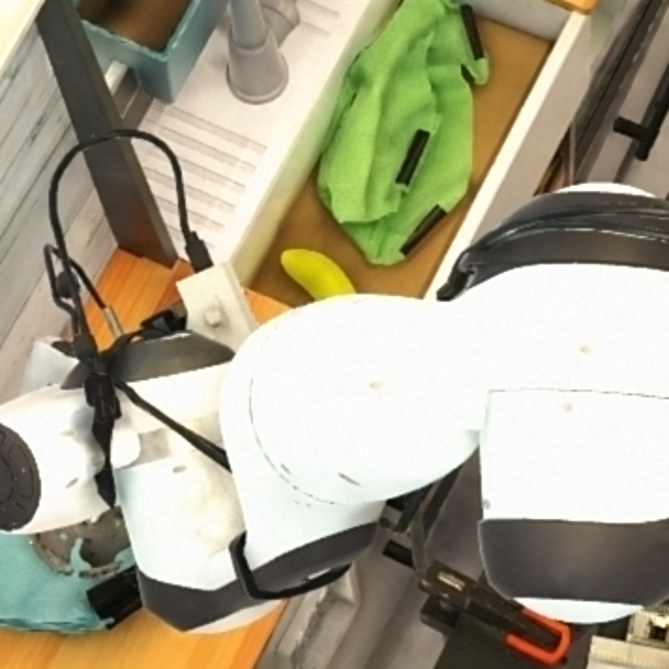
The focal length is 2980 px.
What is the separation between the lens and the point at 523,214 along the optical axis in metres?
1.487

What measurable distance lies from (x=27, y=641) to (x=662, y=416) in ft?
2.870

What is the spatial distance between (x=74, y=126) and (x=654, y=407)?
766 millimetres

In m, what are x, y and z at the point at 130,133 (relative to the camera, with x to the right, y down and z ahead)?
(-0.135, -0.132, 1.969)

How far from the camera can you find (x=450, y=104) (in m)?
2.436

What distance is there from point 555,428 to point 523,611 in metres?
0.589

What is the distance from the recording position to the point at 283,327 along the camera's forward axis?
1.561 m

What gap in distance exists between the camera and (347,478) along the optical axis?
151.5cm

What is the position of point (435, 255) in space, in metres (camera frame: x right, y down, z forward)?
(0.081, -0.063, 2.389)

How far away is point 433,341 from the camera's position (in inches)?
58.59

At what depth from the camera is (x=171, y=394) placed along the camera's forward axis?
1.775 metres

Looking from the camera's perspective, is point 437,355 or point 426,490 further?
point 426,490

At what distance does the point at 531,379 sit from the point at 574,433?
1.42 inches

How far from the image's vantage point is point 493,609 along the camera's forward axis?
201.1 cm

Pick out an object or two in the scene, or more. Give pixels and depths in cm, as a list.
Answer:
- teal cloth (36, 602): 220.4 cm
- yellow banana (312, 267): 237.1 cm
- green cloth (415, 90): 242.9 cm

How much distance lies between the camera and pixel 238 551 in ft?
5.532

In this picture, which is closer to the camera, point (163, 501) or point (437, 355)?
point (437, 355)
